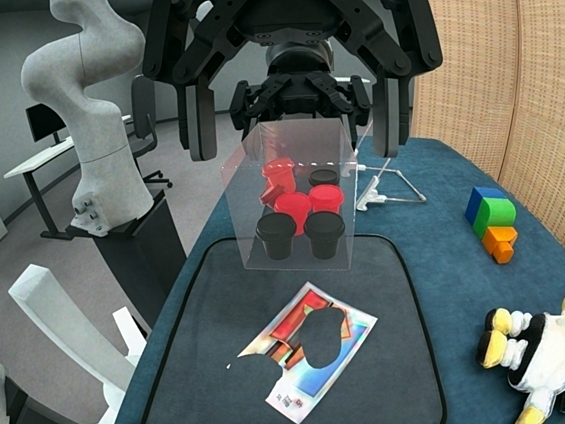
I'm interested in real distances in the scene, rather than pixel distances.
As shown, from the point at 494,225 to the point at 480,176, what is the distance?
0.997 feet

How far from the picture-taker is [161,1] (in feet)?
0.290

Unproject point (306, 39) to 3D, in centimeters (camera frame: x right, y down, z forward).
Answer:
(1.2, -8.5, 10.5)

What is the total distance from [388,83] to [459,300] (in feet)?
0.954

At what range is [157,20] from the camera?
9.2 cm

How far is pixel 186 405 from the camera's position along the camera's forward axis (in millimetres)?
178

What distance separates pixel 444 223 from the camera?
0.389 m

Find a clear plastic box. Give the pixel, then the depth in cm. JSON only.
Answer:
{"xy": [311, 179], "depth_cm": 13.4}

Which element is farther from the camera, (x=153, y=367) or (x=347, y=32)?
(x=153, y=367)

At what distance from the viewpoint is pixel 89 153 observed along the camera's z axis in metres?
0.357

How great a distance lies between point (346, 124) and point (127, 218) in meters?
0.433

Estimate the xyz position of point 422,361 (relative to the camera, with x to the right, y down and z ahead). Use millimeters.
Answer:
(138, 147, 195)

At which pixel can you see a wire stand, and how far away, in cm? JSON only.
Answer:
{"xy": [367, 194], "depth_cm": 42.6}

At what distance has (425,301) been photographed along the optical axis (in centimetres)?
26.5

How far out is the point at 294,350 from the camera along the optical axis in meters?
0.229

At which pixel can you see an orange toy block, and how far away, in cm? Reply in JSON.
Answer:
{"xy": [497, 246], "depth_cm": 28.9}

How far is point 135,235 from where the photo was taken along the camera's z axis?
42.9 centimetres

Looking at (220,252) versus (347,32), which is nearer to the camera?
(347,32)

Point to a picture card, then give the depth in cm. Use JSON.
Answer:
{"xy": [296, 396], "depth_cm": 18.7}

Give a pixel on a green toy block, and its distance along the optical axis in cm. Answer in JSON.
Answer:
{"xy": [486, 215], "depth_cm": 32.3}

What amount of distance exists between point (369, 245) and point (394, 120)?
279 mm

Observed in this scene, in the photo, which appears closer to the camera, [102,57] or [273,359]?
[273,359]
